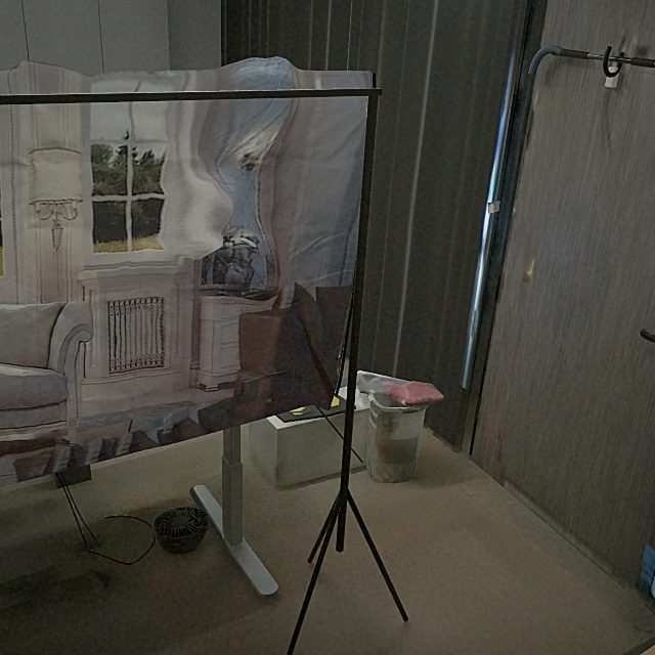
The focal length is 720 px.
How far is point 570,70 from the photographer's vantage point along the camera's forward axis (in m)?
2.436

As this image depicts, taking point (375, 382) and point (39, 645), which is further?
point (375, 382)

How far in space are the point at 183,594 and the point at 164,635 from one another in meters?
0.178

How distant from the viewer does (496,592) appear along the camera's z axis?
255.3 centimetres

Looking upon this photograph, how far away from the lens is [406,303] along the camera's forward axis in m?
3.398

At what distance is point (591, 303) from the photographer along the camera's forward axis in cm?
252.0

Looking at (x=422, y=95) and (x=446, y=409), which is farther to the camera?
(x=446, y=409)

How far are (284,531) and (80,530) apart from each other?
0.750 metres

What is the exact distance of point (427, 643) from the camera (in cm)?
233.5

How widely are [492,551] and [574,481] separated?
0.408 meters

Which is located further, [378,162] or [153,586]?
[378,162]

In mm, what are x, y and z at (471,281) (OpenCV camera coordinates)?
(599, -190, 2999)

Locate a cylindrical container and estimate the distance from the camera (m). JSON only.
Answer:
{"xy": [394, 446], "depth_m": 3.008}

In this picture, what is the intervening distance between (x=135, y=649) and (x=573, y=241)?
1992 millimetres

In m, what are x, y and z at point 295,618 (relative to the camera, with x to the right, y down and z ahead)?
(-0.107, 0.970, 2.399)

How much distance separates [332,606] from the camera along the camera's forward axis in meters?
2.455

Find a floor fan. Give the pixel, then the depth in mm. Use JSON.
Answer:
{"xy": [193, 521], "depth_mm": 2671}

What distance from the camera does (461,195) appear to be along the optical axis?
2.958 meters

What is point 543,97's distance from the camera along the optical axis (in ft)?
8.393
